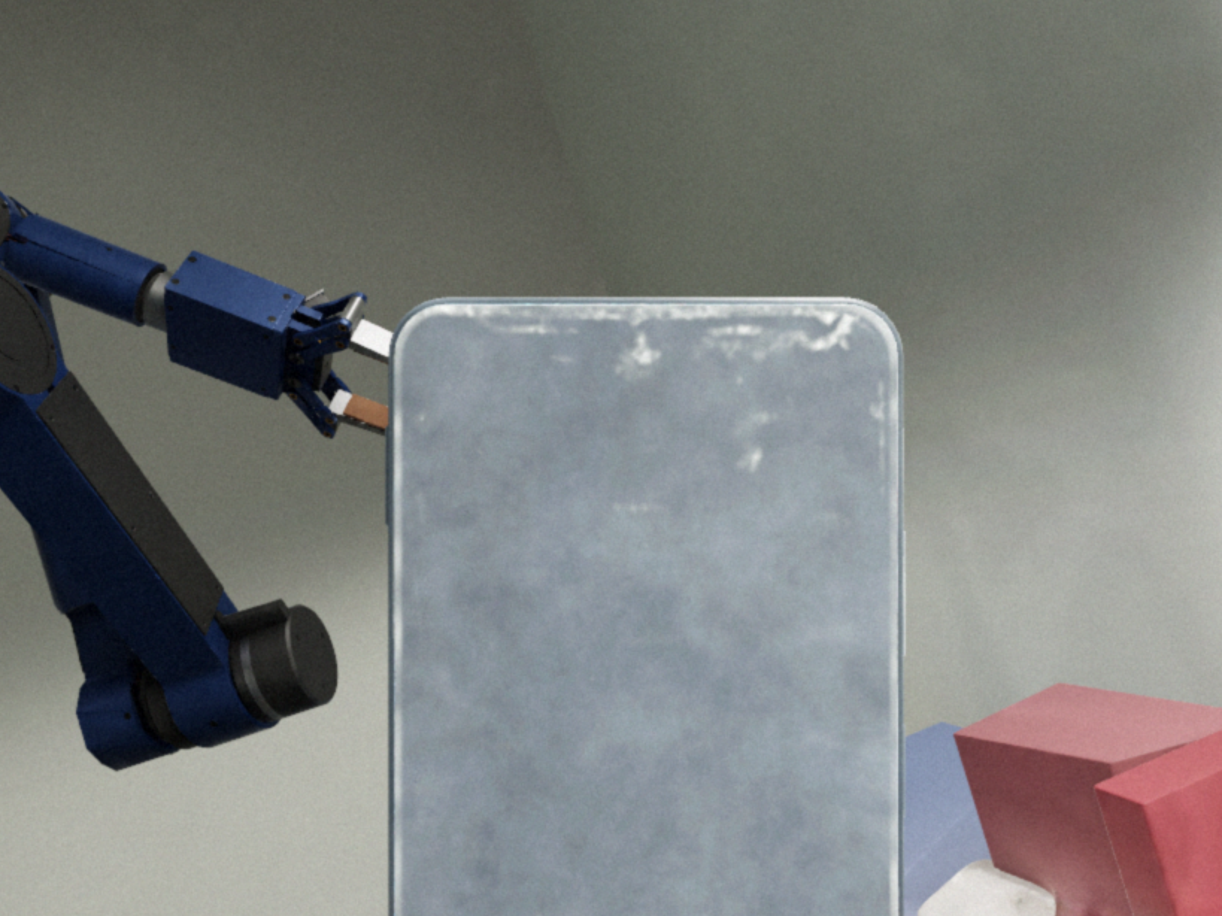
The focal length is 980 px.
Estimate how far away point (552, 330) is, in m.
0.144
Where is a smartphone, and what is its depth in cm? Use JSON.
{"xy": [600, 496], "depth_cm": 14.4}
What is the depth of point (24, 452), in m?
0.562
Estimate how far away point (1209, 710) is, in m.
0.603
